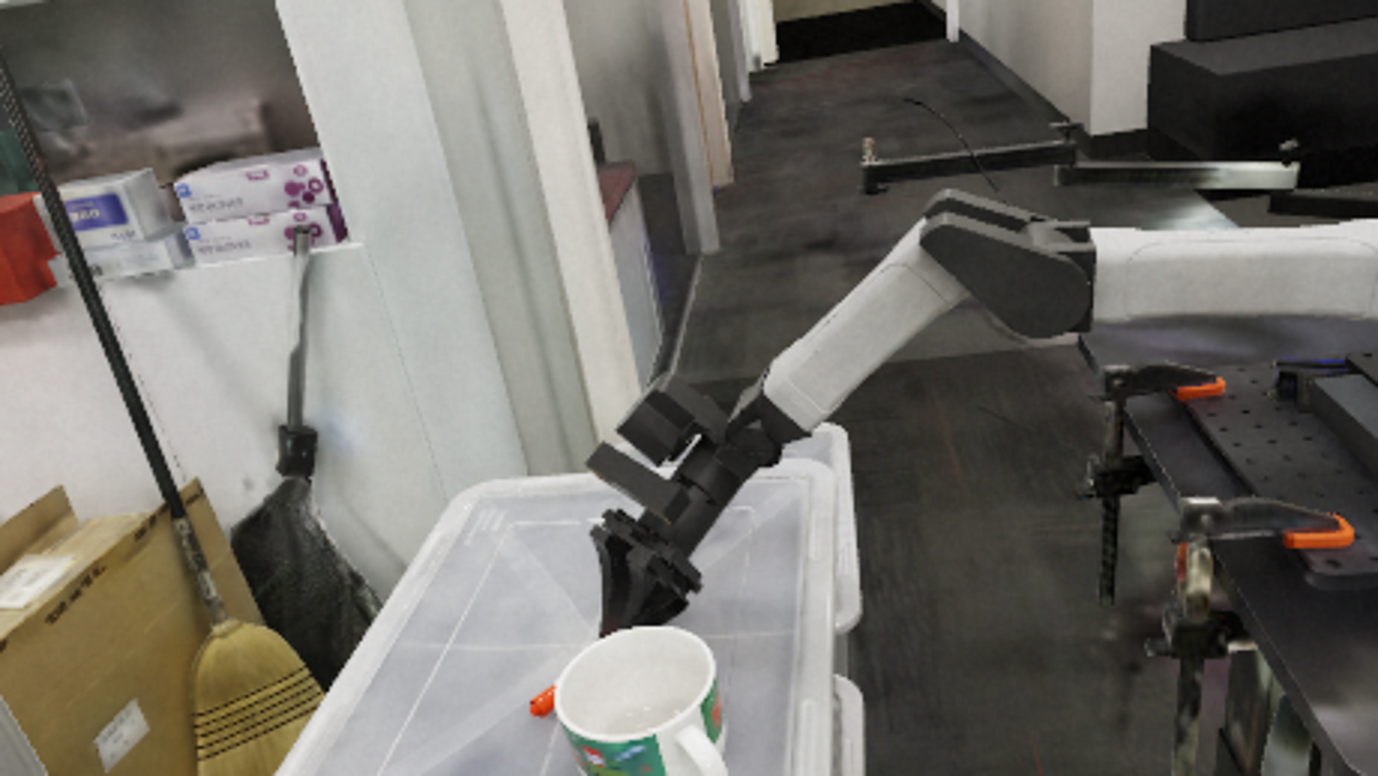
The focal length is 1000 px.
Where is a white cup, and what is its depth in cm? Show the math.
Pixel: (609, 714)
Edges: (563, 729), (724, 716)
Apparent size = √((724 - 563)² + (729 - 716)²) = 162 px
Actual size ≈ 11.5 cm
Distance from the camera = focal length × actual size / apparent size = 1000 × 11.5 / 162 = 71.0 cm
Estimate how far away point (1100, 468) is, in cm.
87.6
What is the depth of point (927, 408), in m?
2.478
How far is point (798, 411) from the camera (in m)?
0.810
